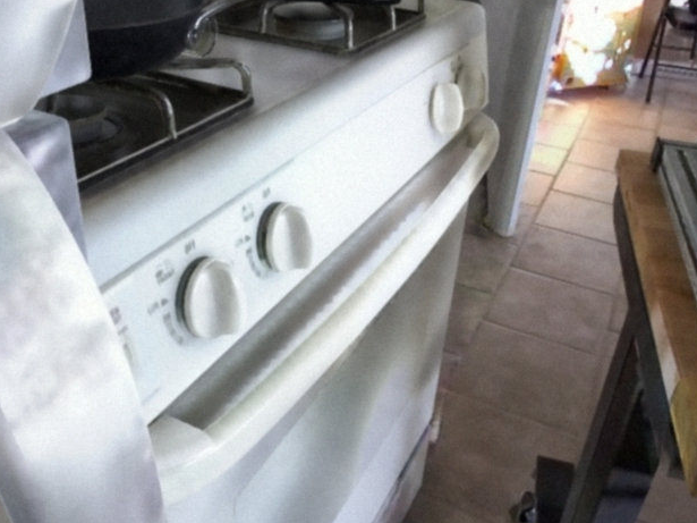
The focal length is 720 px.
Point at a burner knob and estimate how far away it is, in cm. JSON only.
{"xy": [285, 226], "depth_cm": 50.7}
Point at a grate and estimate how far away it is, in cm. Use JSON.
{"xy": [170, 129], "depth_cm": 49.2}
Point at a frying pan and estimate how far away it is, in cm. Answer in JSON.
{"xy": [117, 28], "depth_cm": 44.5}
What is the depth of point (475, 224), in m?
2.36
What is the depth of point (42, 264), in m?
0.19
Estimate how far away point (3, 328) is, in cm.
18.0
